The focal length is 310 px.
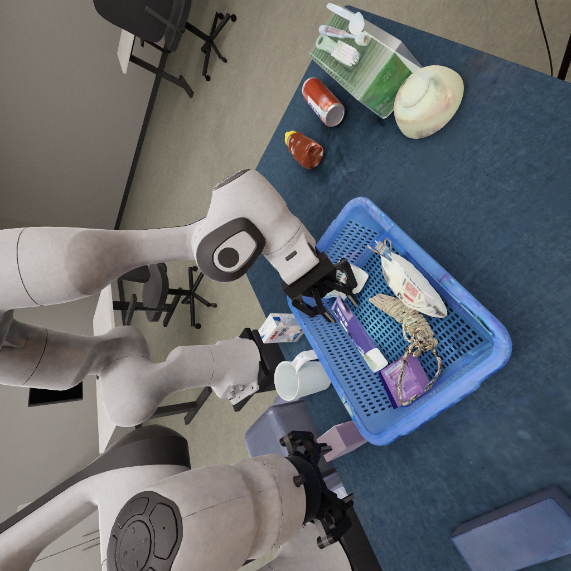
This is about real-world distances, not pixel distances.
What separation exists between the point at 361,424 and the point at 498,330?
252 mm

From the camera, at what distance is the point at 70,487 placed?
332 millimetres

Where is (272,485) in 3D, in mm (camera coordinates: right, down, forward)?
(-13, 204, 311)

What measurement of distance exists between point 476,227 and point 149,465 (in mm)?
555

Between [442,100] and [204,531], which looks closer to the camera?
[204,531]

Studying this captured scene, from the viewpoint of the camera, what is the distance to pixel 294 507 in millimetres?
320

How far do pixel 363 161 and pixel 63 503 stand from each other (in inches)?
28.84

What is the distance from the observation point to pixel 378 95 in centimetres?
57.9

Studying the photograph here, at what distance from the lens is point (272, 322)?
69.6 cm

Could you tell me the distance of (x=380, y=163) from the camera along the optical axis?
63.5 centimetres

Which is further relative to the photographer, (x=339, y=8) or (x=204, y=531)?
(x=339, y=8)

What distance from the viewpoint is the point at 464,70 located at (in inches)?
20.52

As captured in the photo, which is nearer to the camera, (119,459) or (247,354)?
(119,459)

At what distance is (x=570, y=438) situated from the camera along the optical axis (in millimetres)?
383

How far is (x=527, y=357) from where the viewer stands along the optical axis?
0.42 m

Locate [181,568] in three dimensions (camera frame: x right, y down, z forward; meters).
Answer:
(-0.074, 0.202, 0.218)

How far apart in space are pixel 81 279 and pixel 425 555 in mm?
684
